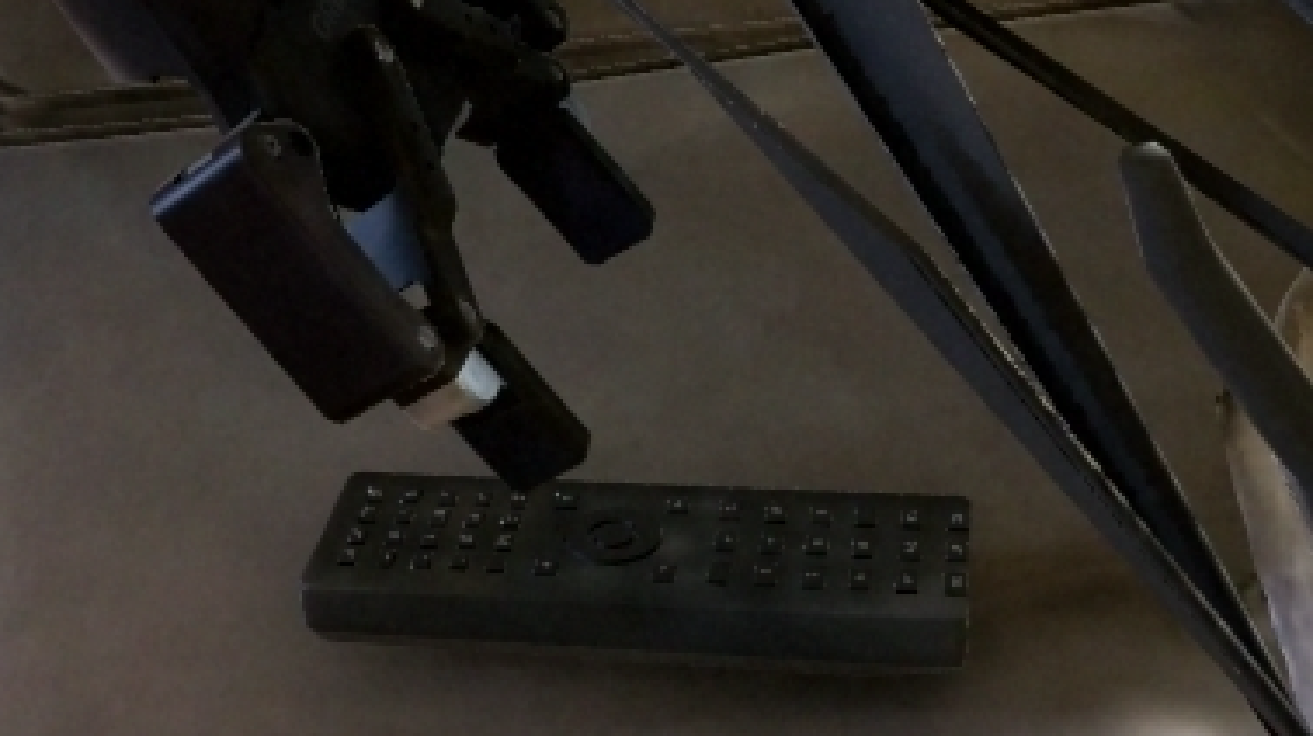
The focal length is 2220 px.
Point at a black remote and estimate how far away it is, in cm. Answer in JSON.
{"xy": [849, 567], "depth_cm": 52.8}
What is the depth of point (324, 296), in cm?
42.9
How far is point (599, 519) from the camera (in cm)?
54.8
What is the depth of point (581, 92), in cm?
79.7
